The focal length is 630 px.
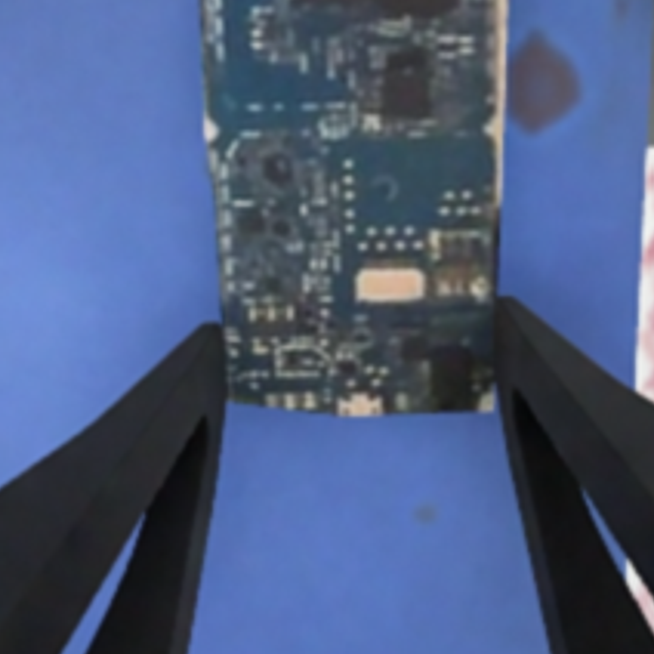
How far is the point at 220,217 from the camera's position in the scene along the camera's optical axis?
0.356 ft

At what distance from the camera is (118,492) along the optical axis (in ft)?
0.249

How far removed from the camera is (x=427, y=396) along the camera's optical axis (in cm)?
12.0

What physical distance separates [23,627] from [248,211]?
64 millimetres

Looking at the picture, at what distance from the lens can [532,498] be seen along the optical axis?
0.323 feet

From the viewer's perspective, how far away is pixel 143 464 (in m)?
0.082

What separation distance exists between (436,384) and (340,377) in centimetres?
1.7

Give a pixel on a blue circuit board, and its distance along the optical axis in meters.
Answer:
[350,232], 0.108 meters

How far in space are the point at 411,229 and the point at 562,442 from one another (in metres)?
0.042

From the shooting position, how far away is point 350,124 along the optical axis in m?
0.100

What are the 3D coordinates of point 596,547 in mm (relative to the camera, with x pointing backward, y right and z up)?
(-95, 37, -27)

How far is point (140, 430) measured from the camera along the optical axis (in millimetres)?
81

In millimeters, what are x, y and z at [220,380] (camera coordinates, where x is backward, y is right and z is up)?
(-116, -17, -7)

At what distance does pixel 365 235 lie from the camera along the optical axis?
0.355ft
